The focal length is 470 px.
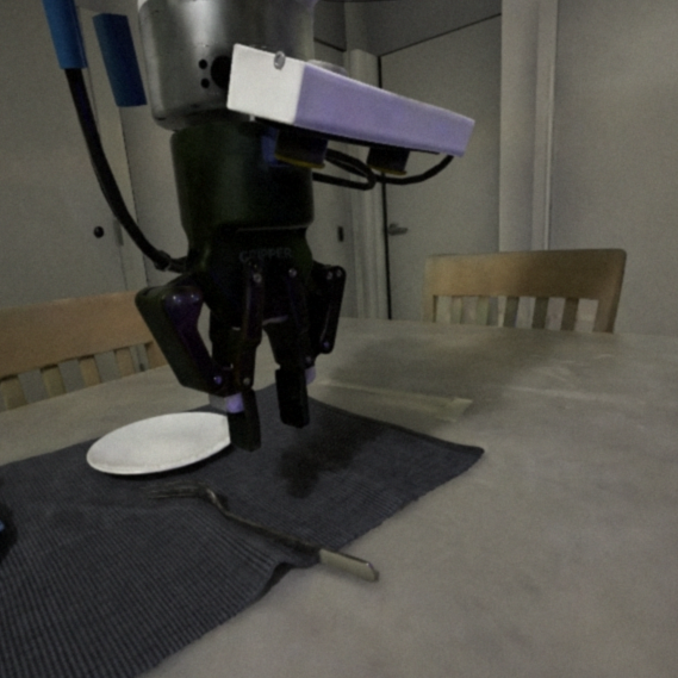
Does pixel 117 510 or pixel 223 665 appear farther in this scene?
pixel 117 510

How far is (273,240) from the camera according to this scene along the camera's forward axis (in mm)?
269

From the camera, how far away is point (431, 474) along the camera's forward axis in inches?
15.14

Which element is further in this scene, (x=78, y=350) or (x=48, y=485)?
(x=78, y=350)

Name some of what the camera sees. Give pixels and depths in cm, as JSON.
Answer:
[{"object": "white plate", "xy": [165, 448], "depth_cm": 45.9}, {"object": "chair", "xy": [481, 280], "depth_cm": 107.2}, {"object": "fork", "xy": [362, 567], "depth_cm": 26.6}]

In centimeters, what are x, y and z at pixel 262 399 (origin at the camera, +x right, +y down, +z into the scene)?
(-9.7, 7.7, 59.3)

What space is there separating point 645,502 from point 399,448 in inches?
7.47

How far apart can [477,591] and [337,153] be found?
0.866ft

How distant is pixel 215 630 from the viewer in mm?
242

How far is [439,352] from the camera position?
0.778 metres

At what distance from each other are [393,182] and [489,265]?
31.20 inches

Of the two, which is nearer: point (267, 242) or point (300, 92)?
point (300, 92)

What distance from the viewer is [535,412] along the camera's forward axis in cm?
50.1

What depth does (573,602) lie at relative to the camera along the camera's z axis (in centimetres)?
24.7

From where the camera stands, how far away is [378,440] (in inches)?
17.82

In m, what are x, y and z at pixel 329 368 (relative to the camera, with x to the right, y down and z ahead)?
(-0.015, 0.046, 0.723)

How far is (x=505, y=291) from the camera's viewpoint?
1041mm

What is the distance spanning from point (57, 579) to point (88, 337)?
59.3cm
